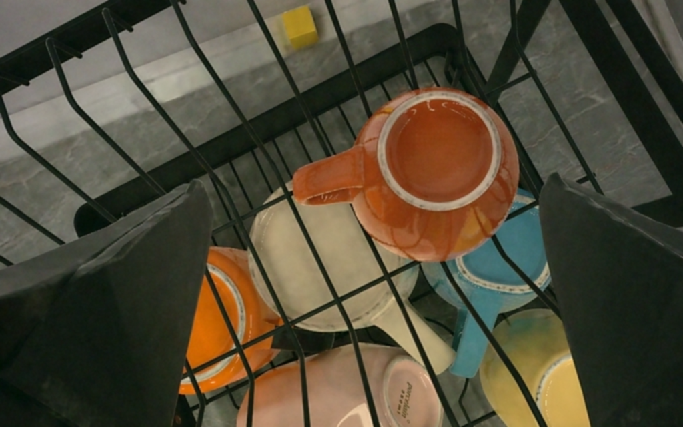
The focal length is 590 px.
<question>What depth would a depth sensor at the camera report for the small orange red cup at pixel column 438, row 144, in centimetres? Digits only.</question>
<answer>18.5</answer>
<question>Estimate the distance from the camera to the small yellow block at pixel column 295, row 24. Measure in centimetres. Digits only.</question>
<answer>44.1</answer>
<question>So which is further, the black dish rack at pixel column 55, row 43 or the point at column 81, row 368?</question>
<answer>black dish rack at pixel column 55, row 43</answer>
